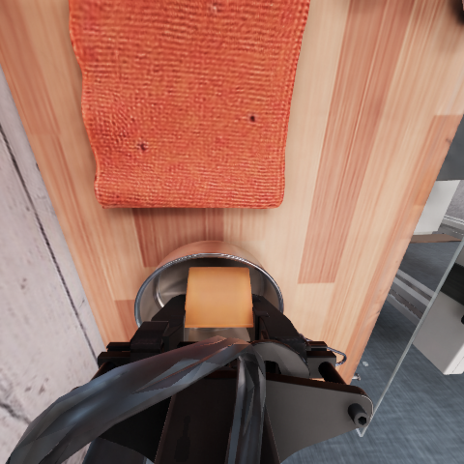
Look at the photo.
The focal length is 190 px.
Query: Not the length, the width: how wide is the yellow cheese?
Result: 3.8 centimetres
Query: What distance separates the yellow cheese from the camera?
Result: 10.8 centimetres
